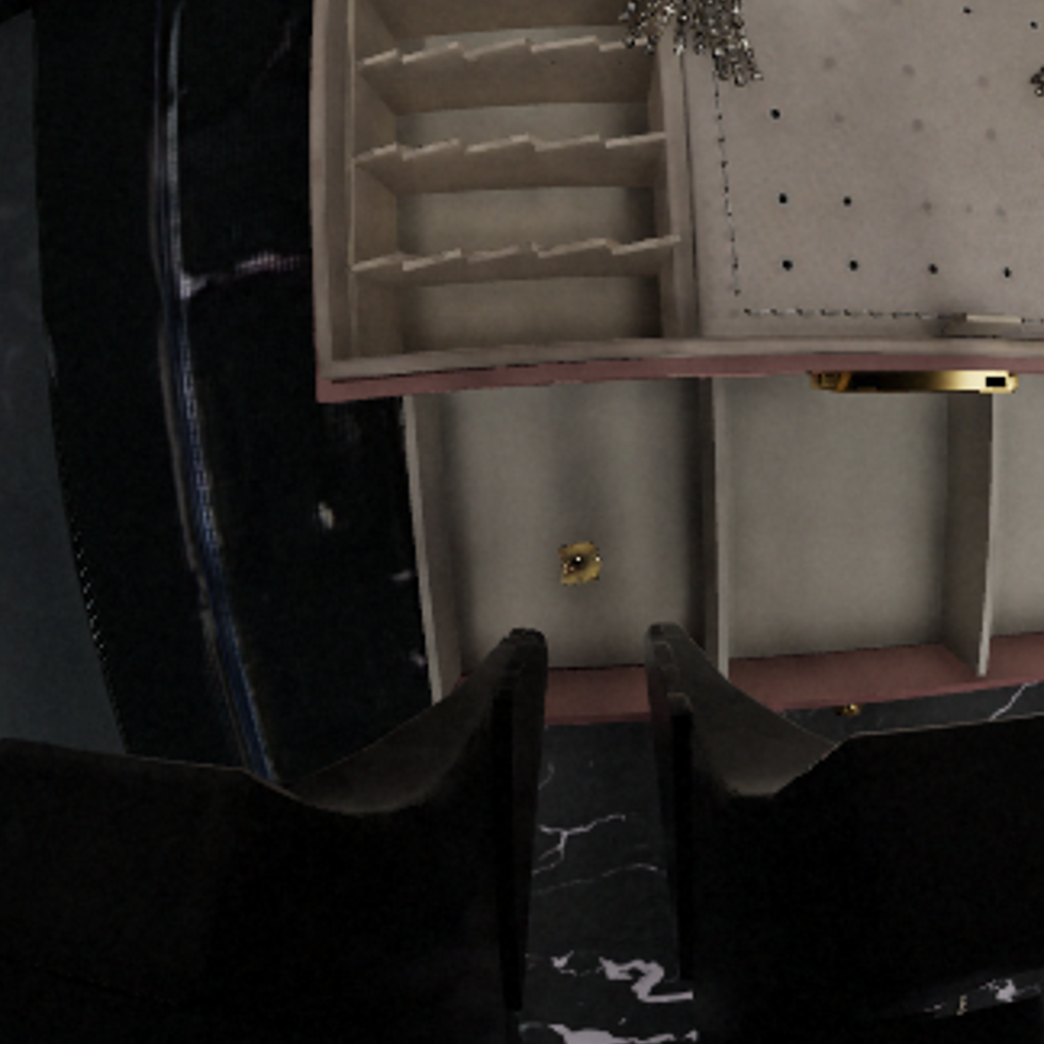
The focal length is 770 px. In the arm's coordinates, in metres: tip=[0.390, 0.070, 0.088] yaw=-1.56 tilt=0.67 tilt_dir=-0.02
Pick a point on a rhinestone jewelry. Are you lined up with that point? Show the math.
Rhinestone jewelry: at (681, 27)
Going straight down, the gripper lands at: (597, 537)
Gap right in the picture ≈ 0.021 m
Gap up in the picture ≈ 0.108 m
Picture right, in the arm's axes = (cos(yaw), sin(yaw)) = (cos(-1.56), sin(-1.56)) = (0.011, -1.000)
Picture up, in the arm's axes = (-sin(yaw), cos(yaw)) = (1.000, 0.011)
Move = gap right × picture right + gap up × picture up = 0.021 × (0.011, -1.000) + 0.108 × (1.000, 0.011) = (0.108, -0.020) m
Target = tip + move = (0.390, 0.070) + (0.108, -0.020) = (0.498, 0.050) m
Length of the move = √(0.108² + (-0.020)²) = 0.110 m
Lined up (within 0.02 m)? 0.110 ≥ 0.02, so no
